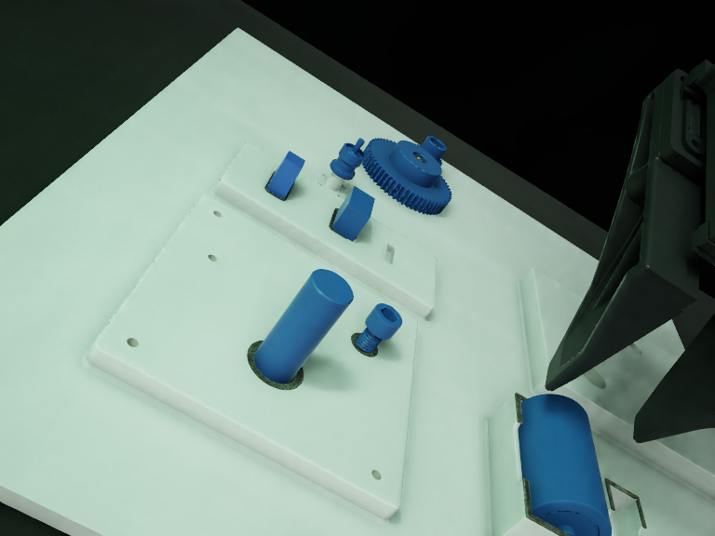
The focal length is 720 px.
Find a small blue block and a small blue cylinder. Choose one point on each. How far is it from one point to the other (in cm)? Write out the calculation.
Small blue block: pixel (291, 163), depth ≈ 33.7 cm
Small blue cylinder: pixel (296, 346), depth ≈ 23.8 cm
Gap in the image plane ≈ 7.6 cm
Depth gap = 33.7 - 23.8 = 9.9 cm
Distance = √(gap in the image plane² + depth gap²) = √(7.6² + 9.9²) = 12.5 cm
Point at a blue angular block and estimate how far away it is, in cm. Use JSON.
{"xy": [354, 218], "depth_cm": 34.1}
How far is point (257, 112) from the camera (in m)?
0.416
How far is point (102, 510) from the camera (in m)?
0.189
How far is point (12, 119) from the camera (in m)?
0.299
